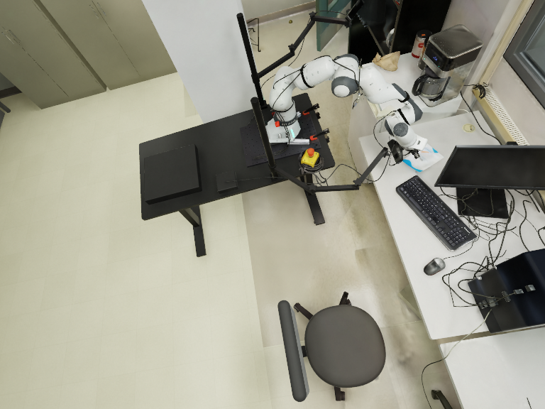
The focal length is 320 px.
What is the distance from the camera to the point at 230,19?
5.741ft

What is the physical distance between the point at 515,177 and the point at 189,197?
1.684 m

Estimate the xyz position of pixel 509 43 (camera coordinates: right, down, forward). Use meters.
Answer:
(1.245, -0.847, 1.758)

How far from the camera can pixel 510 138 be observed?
1834mm

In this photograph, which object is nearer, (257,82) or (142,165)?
(257,82)

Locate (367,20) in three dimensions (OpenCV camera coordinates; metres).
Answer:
(0.756, -1.489, 2.627)

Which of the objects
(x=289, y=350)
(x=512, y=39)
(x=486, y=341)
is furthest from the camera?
(x=512, y=39)

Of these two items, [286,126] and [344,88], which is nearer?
[344,88]

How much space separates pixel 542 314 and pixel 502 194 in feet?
2.727

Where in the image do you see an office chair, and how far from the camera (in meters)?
(343, 330), 1.832 meters

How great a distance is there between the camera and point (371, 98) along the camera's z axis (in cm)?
152.1

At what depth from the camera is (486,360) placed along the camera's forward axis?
1501mm

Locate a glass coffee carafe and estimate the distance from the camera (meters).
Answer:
(421, 85), 1.911 meters

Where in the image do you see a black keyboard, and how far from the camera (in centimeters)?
(457, 238), 173.6 centimeters

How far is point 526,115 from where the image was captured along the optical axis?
5.825ft

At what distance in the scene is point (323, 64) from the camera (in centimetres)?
144.9

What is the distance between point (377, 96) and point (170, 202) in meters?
1.272

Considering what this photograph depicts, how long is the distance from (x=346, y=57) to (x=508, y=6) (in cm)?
83.0

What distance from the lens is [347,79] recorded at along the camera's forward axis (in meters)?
1.429

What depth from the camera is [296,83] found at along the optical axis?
1.550 m

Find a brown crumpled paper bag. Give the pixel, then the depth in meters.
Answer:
(390,60), 2.140 meters
